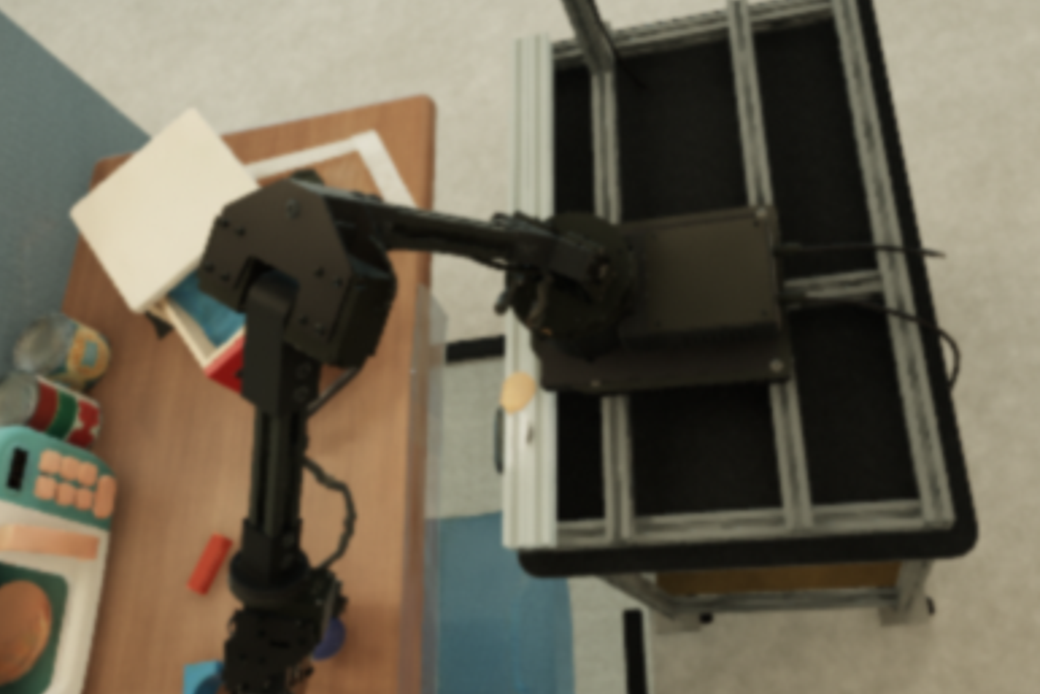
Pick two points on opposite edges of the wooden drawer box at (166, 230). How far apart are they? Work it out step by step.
Physical size ≈ 15.0 cm
Endpoints: (111, 278), (242, 166)
Size in pixels = sqrt((242 - 111)^2 + (278 - 166)^2) = 172 px
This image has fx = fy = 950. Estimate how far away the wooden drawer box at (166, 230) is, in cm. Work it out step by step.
Depth = focal length * physical size / size in pixels = 950 * 15.0 / 172 = 82.8 cm
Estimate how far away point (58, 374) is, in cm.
88.4
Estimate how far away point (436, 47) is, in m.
1.900
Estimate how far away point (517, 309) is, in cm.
71.9
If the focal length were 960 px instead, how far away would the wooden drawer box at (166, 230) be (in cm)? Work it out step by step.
Depth = focal length * physical size / size in pixels = 960 * 15.0 / 172 = 83.7 cm
